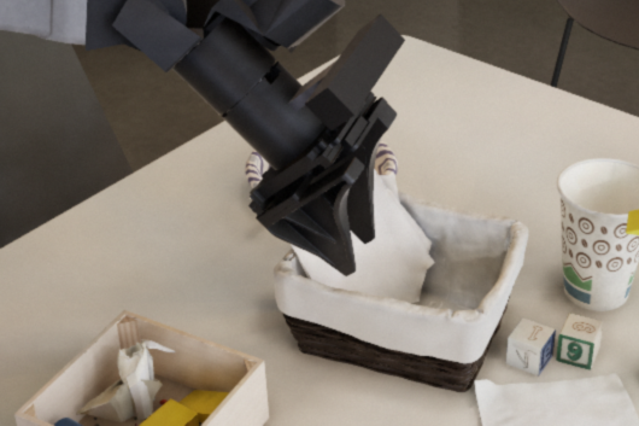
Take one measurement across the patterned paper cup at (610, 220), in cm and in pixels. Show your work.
True size ~ 13.4 cm
Endpoints: (610, 158), (610, 309)
Apparent size = 309 - 158 = 151 px
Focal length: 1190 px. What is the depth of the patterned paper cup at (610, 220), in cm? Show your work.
Depth = focal length * true size / apparent size = 1190 * 13.4 / 151 = 105.6 cm
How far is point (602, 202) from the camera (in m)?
1.066
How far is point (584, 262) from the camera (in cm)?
102.2
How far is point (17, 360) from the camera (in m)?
1.000
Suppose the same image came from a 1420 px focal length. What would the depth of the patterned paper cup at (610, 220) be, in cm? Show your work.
Depth = focal length * true size / apparent size = 1420 * 13.4 / 151 = 126.0 cm
